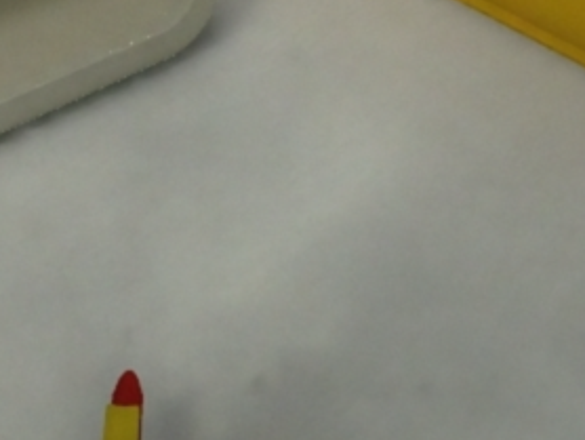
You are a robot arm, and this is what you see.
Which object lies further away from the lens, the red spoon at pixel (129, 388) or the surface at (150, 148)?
The surface at (150, 148) is deeper.

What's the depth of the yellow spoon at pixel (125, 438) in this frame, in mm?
I'd estimate 97 mm.

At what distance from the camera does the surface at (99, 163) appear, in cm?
18 cm, roughly.

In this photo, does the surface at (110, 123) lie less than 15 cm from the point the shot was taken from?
No.

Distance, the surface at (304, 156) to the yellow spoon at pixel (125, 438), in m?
~0.12 m

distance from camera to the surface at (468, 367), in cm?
16 cm or so.

